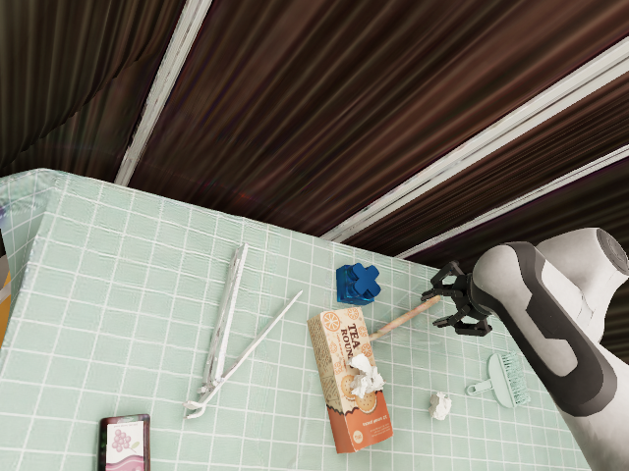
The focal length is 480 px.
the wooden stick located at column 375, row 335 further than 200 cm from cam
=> No.
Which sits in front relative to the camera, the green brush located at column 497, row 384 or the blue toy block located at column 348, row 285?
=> Of the green brush located at column 497, row 384 and the blue toy block located at column 348, row 285, the lower depth value goes to the blue toy block.
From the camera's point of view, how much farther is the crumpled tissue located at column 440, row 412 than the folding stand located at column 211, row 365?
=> Relative to the camera, the crumpled tissue located at column 440, row 412 is deeper than the folding stand located at column 211, row 365 by 18.1 cm.
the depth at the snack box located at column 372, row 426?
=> In this image, the depth of the snack box located at column 372, row 426 is roughly 78.4 cm.
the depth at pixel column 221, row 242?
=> The camera is separated from pixel column 221, row 242 by 81.5 cm.
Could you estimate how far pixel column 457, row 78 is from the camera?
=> From the viewpoint of this photo, pixel column 457, row 78 is 70.3 cm away.
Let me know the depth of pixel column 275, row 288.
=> From where the picture was taken, pixel column 275, row 288 is about 83.8 cm away.
